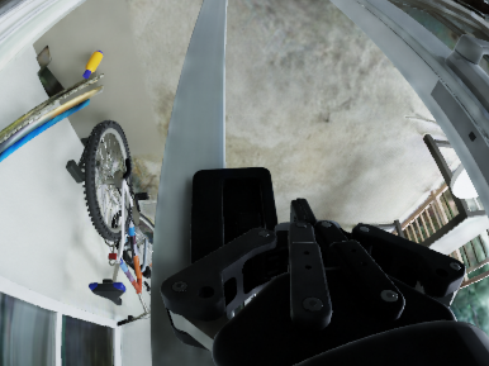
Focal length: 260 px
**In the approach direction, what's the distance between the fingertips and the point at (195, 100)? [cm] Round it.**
10 cm

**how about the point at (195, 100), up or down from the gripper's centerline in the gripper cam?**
up

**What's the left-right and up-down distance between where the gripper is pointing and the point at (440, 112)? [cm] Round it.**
right by 11 cm, up by 7 cm

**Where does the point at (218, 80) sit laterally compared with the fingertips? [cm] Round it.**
left by 6 cm

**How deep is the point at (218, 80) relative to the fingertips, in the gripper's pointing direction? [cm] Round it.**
13 cm

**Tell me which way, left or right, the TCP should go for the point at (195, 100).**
left

